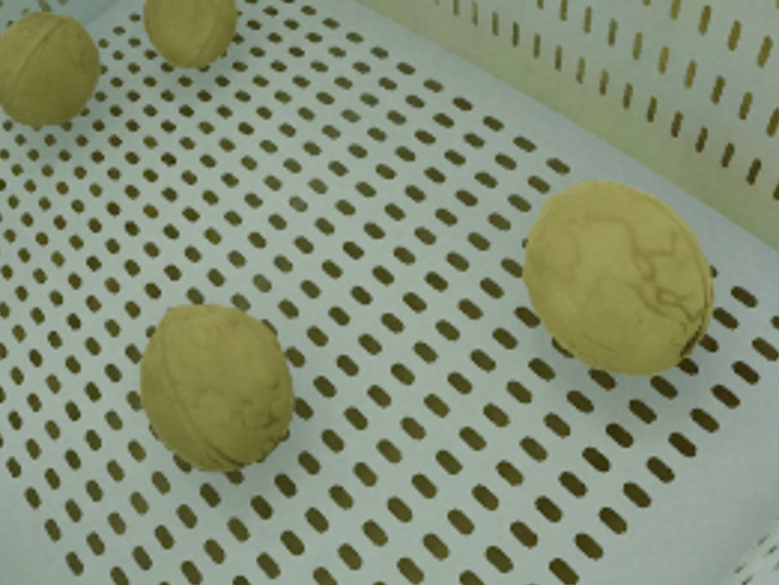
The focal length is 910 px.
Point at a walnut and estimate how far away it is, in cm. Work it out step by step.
Location: (219, 401)
Endpoints: (217, 304), (217, 470)
Apparent span = 470 − 304 = 166 px
Actual span ≈ 3.7 cm
Depth = focal length × actual span / apparent span = 910 × 3.7 / 166 = 20.3 cm
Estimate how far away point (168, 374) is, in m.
0.191
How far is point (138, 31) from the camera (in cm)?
31.0
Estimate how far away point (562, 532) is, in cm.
18.7
